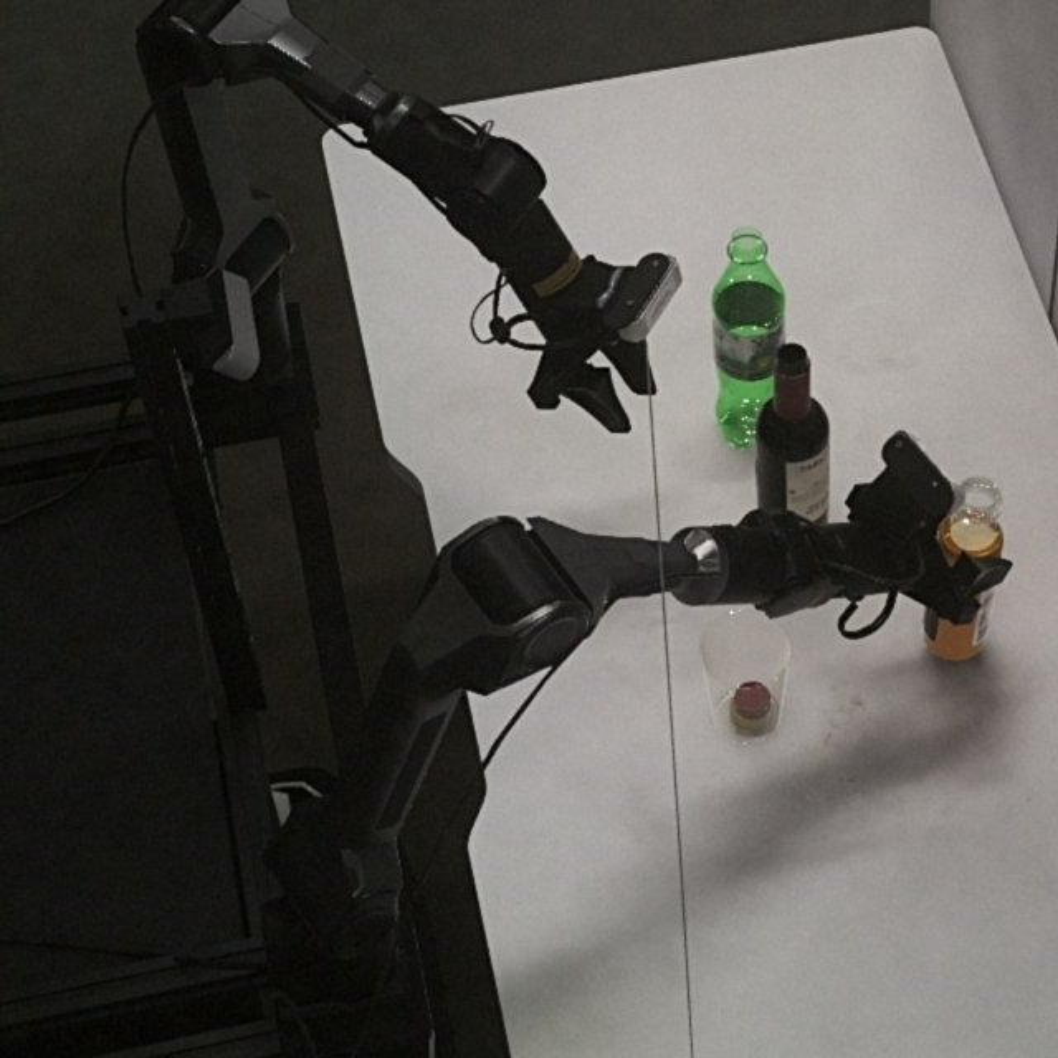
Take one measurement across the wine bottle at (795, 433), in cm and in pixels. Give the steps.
True span ~ 6.1 cm
Edges: (753, 433), (829, 433)
Apparent span = 829 - 753 = 76 px
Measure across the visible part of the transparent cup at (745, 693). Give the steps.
True span ~ 11.2 cm
Edges: (745, 610), (745, 743)
Apparent span = 743 - 610 = 133 px
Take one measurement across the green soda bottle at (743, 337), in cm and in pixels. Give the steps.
True span ~ 6.2 cm
Edges: (712, 339), (786, 336)
Apparent span = sqrt((786 - 712)**2 + (339 - 336)**2) = 74 px
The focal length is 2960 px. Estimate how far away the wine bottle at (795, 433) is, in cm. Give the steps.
Distance from the camera = focal length * true span / apparent span = 2960 * 6.1 / 76 = 237.6 cm
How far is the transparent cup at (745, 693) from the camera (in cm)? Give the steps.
Distance from the camera = focal length * true span / apparent span = 2960 * 11.2 / 133 = 249.3 cm
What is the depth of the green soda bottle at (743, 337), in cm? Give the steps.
Distance from the camera = focal length * true span / apparent span = 2960 * 6.2 / 74 = 248.0 cm
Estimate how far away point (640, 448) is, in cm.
255.8
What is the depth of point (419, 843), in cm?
318.5
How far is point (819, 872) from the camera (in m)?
2.31
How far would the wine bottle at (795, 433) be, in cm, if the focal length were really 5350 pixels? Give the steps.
Distance from the camera = focal length * true span / apparent span = 5350 * 6.1 / 76 = 429.4 cm
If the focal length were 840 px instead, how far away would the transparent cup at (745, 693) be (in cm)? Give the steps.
Distance from the camera = focal length * true span / apparent span = 840 * 11.2 / 133 = 70.7 cm
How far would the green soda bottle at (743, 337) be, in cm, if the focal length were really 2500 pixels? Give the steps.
Distance from the camera = focal length * true span / apparent span = 2500 * 6.2 / 74 = 209.5 cm
